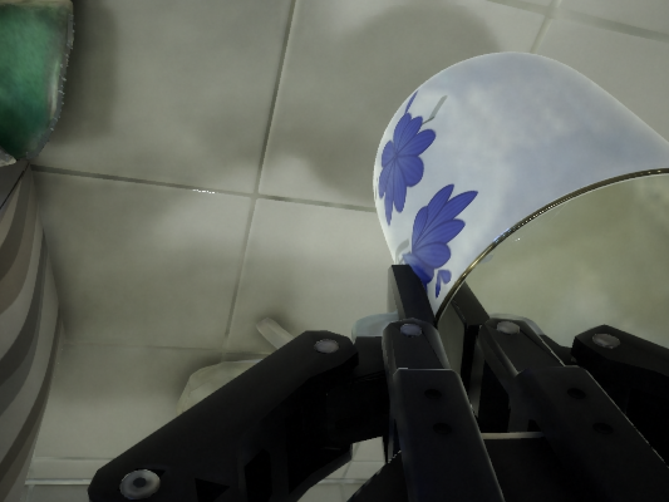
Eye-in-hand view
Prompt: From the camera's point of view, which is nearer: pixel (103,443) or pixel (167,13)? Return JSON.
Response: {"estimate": "pixel (167,13)"}

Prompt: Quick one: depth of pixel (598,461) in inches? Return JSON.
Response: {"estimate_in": 3.4}

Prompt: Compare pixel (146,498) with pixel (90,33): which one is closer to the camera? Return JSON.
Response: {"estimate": "pixel (146,498)"}

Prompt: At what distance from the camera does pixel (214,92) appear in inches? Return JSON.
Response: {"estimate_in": 10.3}

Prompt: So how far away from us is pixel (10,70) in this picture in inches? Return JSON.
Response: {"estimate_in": 9.1}

